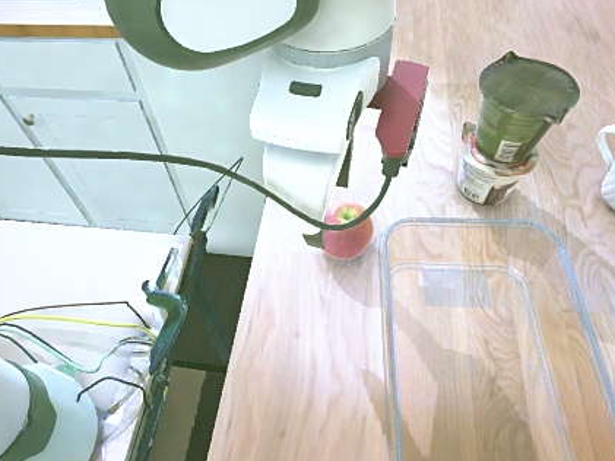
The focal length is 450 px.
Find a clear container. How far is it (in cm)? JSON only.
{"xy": [476, 291], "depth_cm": 51.7}
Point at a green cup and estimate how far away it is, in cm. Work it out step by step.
Location: (536, 104)
Edges: (482, 70), (545, 134)
Span in the image = sqrt((545 - 482)^2 + (134 - 70)^2) = 90 px
Actual span: about 9.6 cm
Depth = focal length * actual span / span in the image = 450 * 9.6 / 90 = 48.0 cm
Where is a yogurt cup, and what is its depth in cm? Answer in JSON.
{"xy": [488, 177], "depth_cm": 54.1}
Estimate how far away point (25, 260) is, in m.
0.76
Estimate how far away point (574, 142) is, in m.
0.64
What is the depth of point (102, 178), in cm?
140.1
